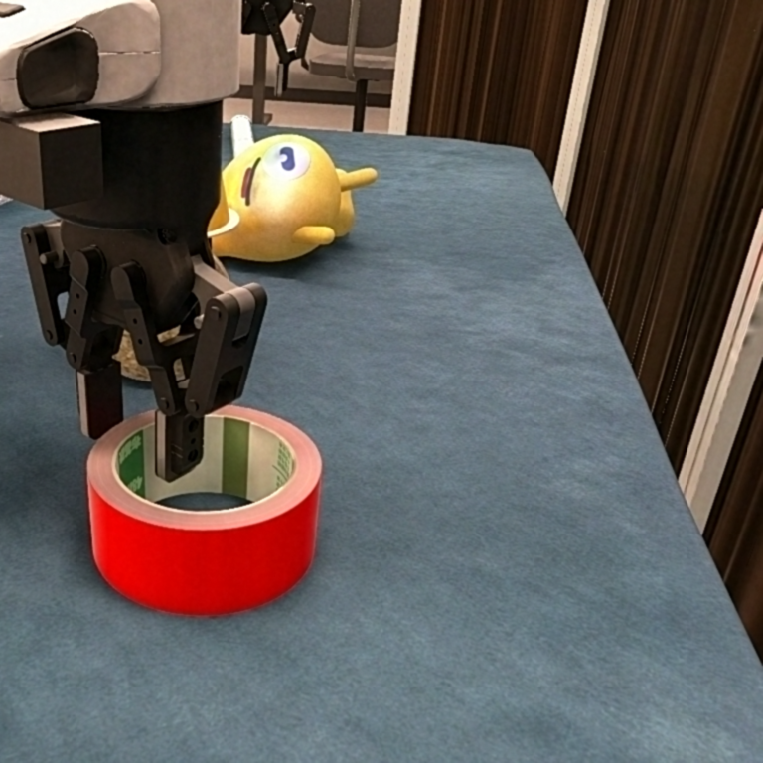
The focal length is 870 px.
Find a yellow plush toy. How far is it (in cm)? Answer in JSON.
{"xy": [307, 198], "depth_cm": 69.9}
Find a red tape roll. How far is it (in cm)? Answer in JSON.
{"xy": [214, 571], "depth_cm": 35.6}
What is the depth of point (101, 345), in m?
0.42
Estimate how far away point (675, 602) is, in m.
0.39
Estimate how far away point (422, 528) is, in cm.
42.7
